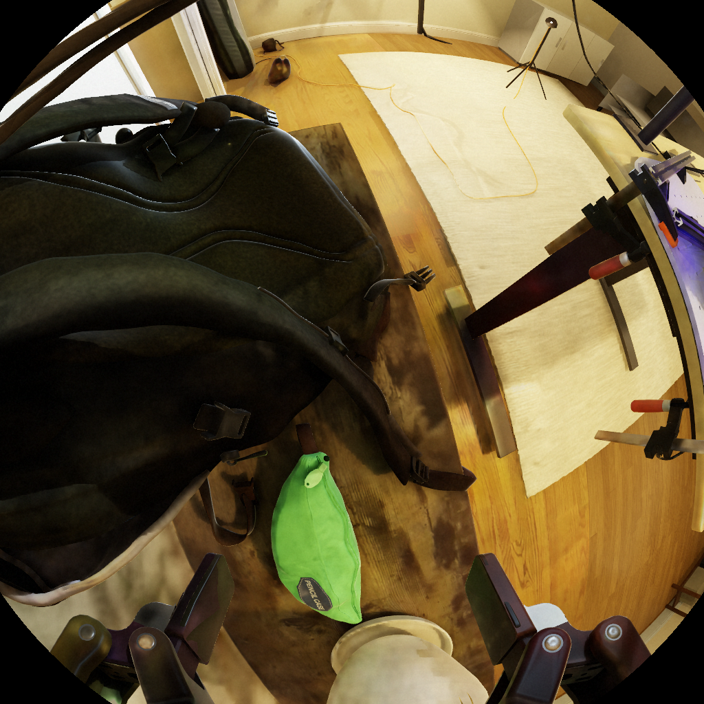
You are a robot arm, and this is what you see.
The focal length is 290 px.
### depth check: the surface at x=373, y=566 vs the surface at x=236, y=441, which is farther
the surface at x=373, y=566

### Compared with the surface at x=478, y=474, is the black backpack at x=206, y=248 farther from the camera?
no

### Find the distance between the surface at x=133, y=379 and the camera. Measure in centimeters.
13.3 cm

